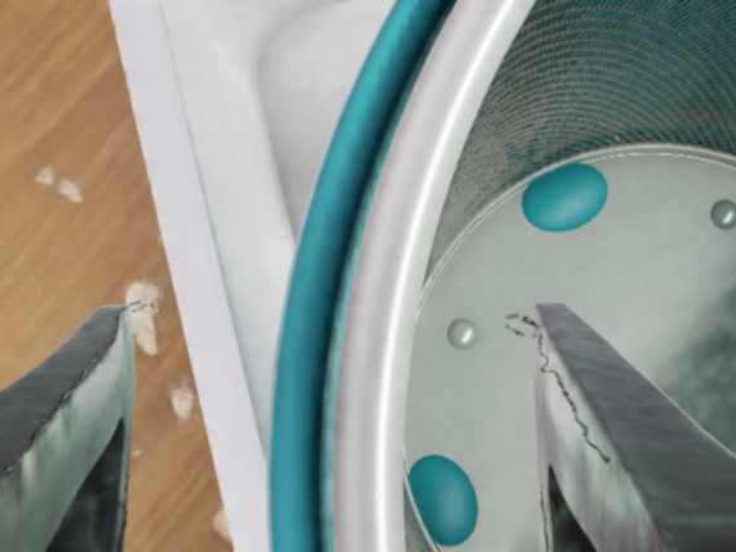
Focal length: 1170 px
Depth of the surface at x=734, y=293 from the viewer, in cm? No need to be exact. 41
I'd like the distance from the camera to the surface at x=320, y=173. (Unit: cm) No need to be exact. 15
Quick one: depth of the surface at x=635, y=309, in cm? No need to be exact. 41
